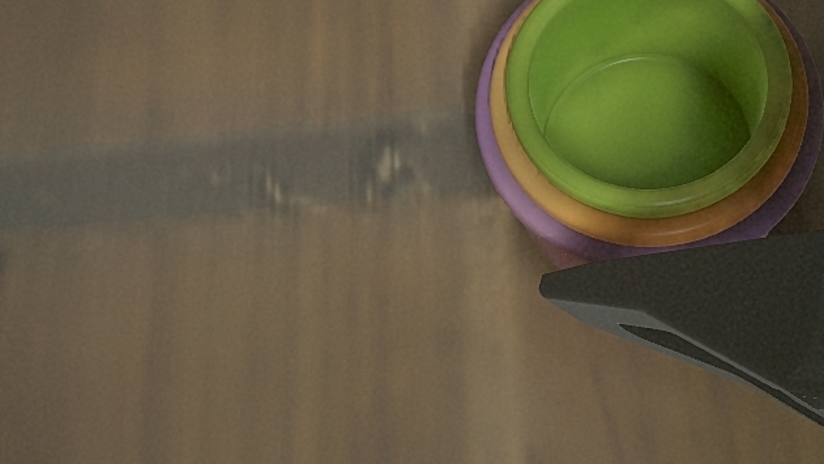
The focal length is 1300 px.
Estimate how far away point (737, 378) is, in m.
0.205
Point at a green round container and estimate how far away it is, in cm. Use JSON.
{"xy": [678, 85], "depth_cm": 26.3}
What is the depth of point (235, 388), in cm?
26.0
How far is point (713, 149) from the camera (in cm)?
25.6
